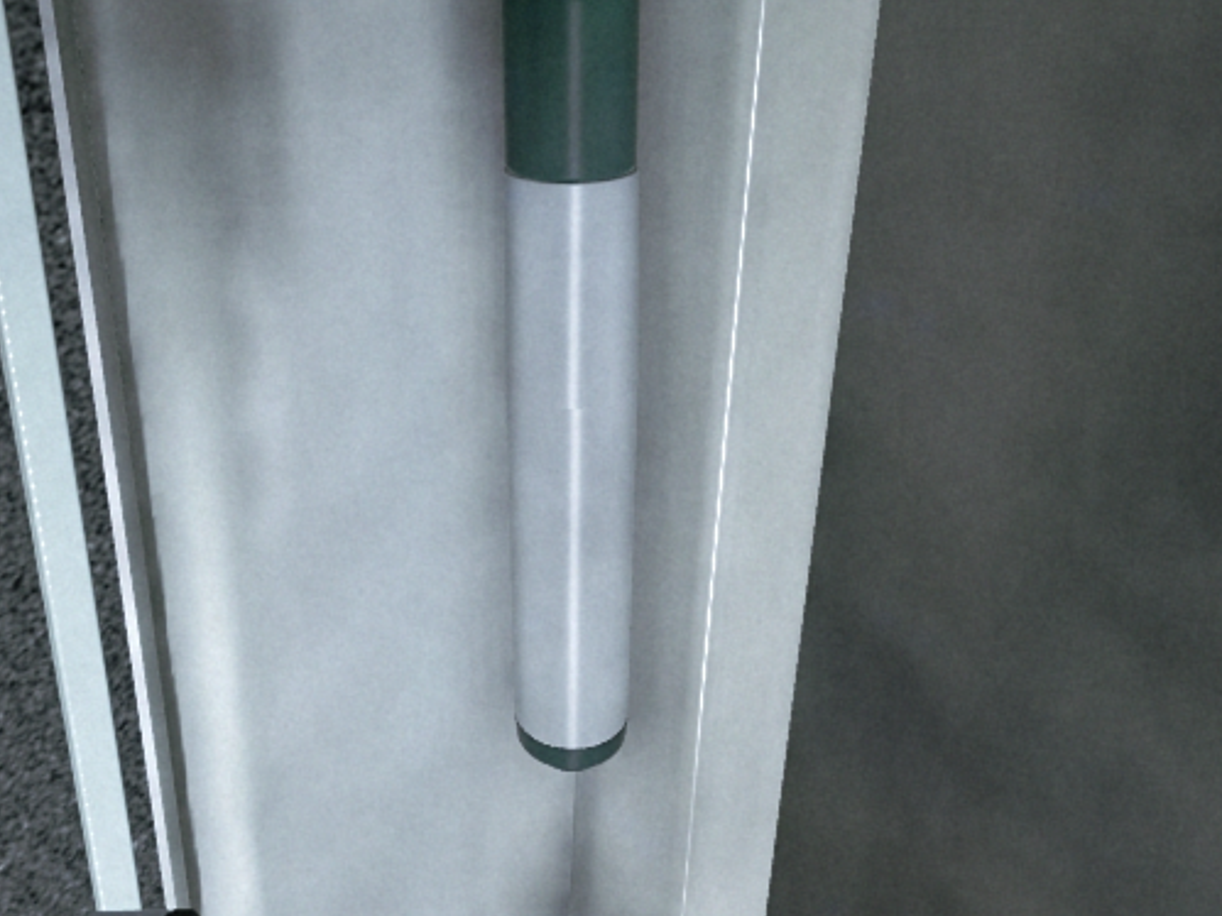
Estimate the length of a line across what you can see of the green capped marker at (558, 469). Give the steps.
Physical size ≈ 1.8 cm
Edge pixels: (506, 469), (633, 469)
Size in the image = 633 - 506 = 127 px
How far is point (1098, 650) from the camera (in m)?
0.434
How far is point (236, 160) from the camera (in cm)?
12.4
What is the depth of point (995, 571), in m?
0.464
